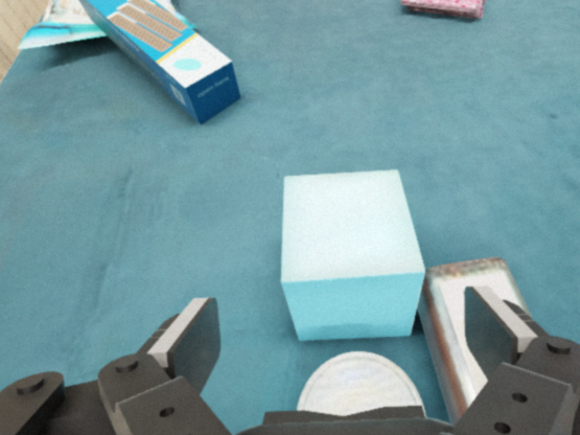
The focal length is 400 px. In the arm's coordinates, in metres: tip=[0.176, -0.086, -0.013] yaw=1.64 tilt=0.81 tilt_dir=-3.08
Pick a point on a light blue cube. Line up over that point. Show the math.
Light blue cube: at (333, 234)
Where the gripper would land: (343, 363)
Gap right in the picture ≈ -0.002 m
Gap up in the picture ≈ 0.054 m
Picture right, in the arm's axes = (cos(yaw), sin(yaw)) = (cos(1.64), sin(1.64)) = (-0.069, 0.998)
Picture up, in the arm's axes = (-sin(yaw), cos(yaw)) = (-0.998, -0.069)
Move = gap right · picture right + gap up · picture up = -0.002 · (-0.069, 0.998) + 0.054 · (-0.998, -0.069) = (-0.054, -0.006) m
New position = tip + move = (0.176, -0.086) + (-0.054, -0.006) = (0.122, -0.092) m
Distance to move = √((-0.054)² + (-0.006)²) = 0.054 m
Lined up before the move (within 0.02 m)? 0.054 ≥ 0.02, so no
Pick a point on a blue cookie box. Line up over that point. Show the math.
Blue cookie box: at (159, 55)
Where the gripper would land: (343, 363)
Gap right in the picture ≈ -0.150 m
Gap up in the picture ≈ 0.255 m
Picture right, in the arm's axes = (cos(yaw), sin(yaw)) = (cos(1.64), sin(1.64)) = (-0.069, 0.998)
Picture up, in the arm's axes = (-sin(yaw), cos(yaw)) = (-0.998, -0.069)
Move = gap right · picture right + gap up · picture up = -0.150 · (-0.069, 0.998) + 0.255 · (-0.998, -0.069) = (-0.244, -0.167) m
New position = tip + move = (0.176, -0.086) + (-0.244, -0.167) = (-0.068, -0.253) m
Distance to move = √((-0.244)² + (-0.167)²) = 0.296 m
Lined up before the move (within 0.02 m)? 0.296 ≥ 0.02, so no
